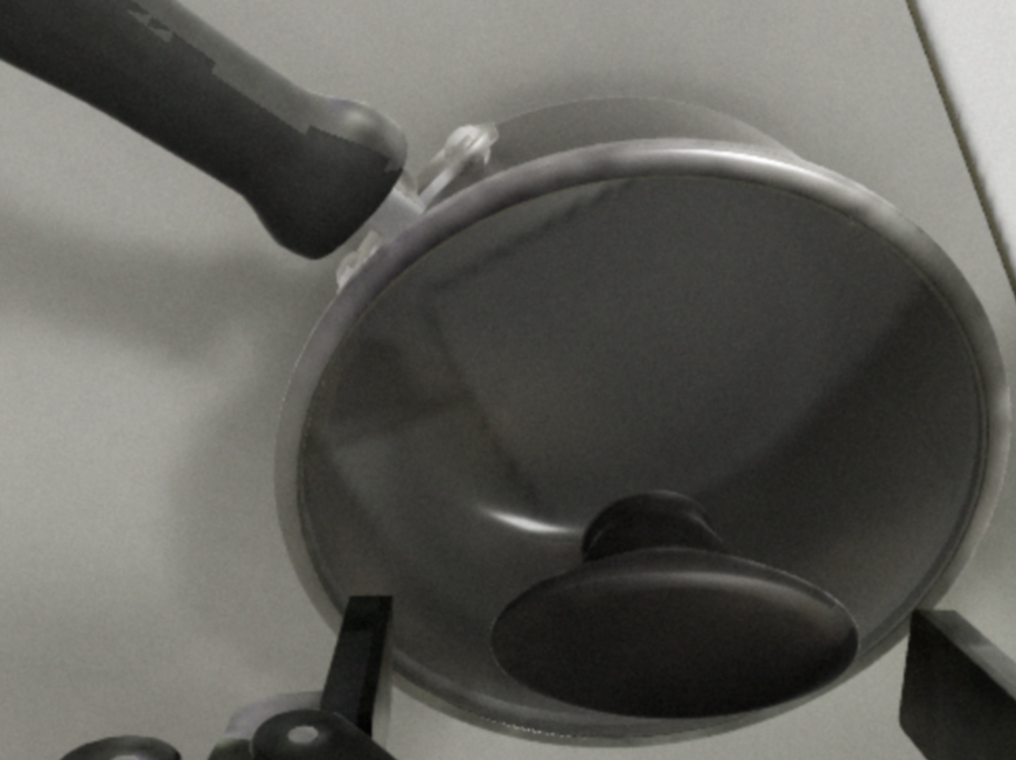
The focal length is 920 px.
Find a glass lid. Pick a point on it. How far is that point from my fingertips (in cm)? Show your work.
Where the fingertips would meet: pixel (634, 626), depth ≈ 16.5 cm
Glass lid: pixel (586, 410), depth ≈ 17.1 cm
Forward = object depth - fingertip depth = 17.1 - 16.5 = 0.6 cm
Right of the fingertips ≈ -0.8 cm
Down from the fingertips ≈ -3.8 cm
Straight-line distance = sqrt(forward^2 + right^2 + down^2) = sqrt(0.6^2 + (-0.8)^2 + (-3.8)^2) = 3.9 cm
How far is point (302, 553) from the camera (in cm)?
20.0
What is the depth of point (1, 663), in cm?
32.3
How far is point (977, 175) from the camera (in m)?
0.24
